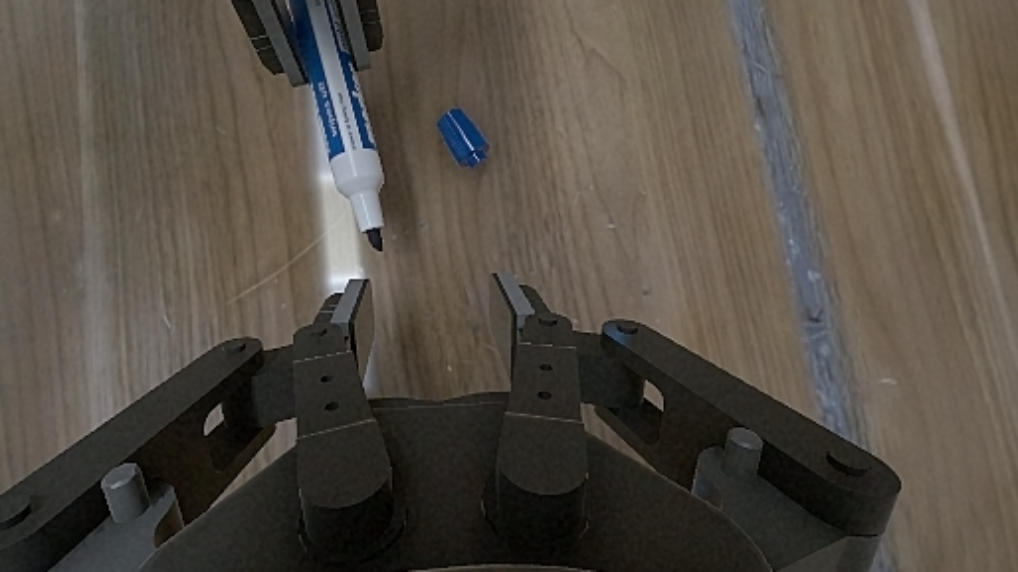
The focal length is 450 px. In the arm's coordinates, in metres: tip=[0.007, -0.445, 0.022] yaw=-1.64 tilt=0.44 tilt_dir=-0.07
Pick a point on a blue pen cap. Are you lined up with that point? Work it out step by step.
Blue pen cap: pixel (458, 137)
Where the gripper would land: (430, 308)
Offset right in the picture: about 0.016 m
Offset up in the picture: about 0.080 m
Picture right, in the arm's axes = (cos(yaw), sin(yaw)) = (cos(-1.64), sin(-1.64)) = (-0.069, -0.998)
Picture up, in the arm's axes = (-sin(yaw), cos(yaw)) = (0.998, -0.069)
Move = offset right * picture right + offset up * picture up = 0.016 * (-0.069, -0.998) + 0.080 * (0.998, -0.069) = (0.079, -0.021) m
Target = tip + move = (0.007, -0.445) + (0.079, -0.021) = (0.086, -0.466) m
Length of the move = sqrt(0.079^2 + (-0.021)^2) = 0.082 m
Lined up (within 0.02 m)? 0.082 >= 0.02, so no
